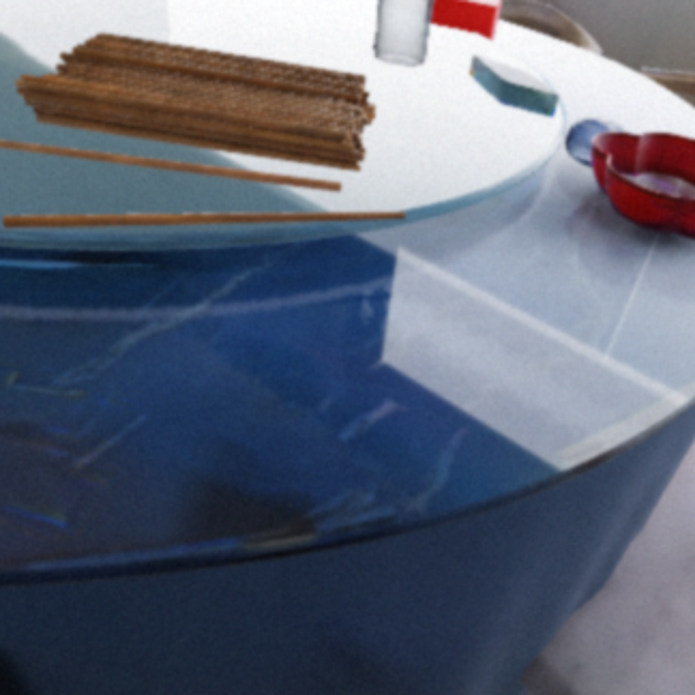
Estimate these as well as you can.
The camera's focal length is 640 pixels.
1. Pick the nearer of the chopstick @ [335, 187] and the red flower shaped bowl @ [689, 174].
chopstick
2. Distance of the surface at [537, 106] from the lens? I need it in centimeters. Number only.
69.7
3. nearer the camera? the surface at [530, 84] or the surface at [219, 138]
surface at [219, 138]
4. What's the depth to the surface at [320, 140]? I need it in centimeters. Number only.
51.4
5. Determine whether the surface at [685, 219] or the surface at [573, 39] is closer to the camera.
surface at [685, 219]
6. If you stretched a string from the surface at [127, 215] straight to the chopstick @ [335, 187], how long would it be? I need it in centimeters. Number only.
14.9
